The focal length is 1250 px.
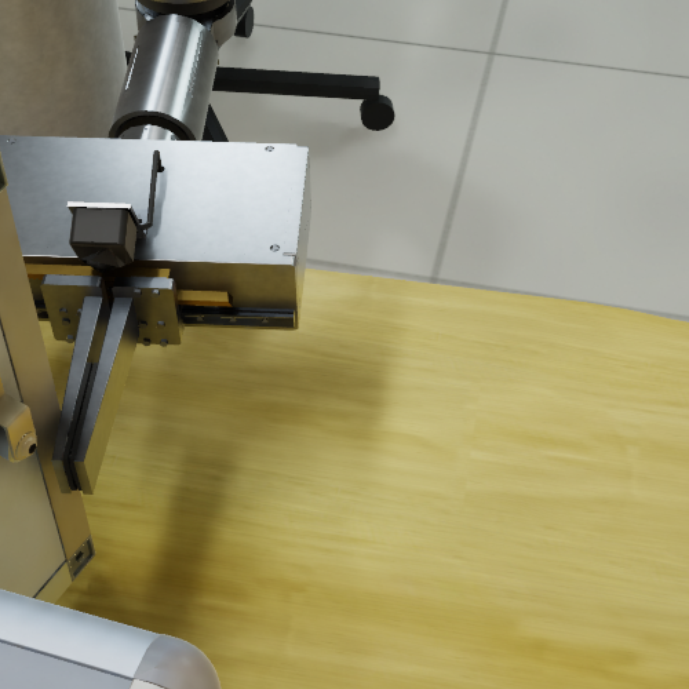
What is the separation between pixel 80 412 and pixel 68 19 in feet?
1.226

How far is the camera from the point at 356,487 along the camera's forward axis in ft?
2.085

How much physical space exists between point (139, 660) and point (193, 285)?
1.075 feet

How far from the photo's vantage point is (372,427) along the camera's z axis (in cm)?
66.3

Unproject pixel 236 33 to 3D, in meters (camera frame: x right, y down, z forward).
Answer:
(-0.194, -0.558, 2.236)

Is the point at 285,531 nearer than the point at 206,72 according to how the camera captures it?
Yes

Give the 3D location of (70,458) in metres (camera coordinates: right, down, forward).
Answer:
(-0.109, 0.045, 0.495)

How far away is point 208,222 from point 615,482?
0.246 m

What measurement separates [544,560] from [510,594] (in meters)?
0.027

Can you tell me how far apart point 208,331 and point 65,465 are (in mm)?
225

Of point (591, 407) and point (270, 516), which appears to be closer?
point (270, 516)

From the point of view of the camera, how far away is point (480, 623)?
1.906 feet

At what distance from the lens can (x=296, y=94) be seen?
6.540ft

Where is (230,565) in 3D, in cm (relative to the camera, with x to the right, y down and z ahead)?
(-5.5, 10.7, 60.3)

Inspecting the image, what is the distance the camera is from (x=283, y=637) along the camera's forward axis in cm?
57.6

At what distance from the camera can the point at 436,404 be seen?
67.4 cm

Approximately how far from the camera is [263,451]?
65.2 cm

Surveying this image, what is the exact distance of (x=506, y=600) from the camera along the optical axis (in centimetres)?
59.0

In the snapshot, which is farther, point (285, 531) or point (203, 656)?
point (285, 531)

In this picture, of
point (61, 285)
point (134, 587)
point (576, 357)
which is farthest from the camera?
point (576, 357)

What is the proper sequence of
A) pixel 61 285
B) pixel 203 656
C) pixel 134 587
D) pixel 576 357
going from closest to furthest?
pixel 203 656
pixel 61 285
pixel 134 587
pixel 576 357

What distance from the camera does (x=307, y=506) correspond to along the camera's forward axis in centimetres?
62.7

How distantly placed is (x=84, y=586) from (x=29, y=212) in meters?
0.179
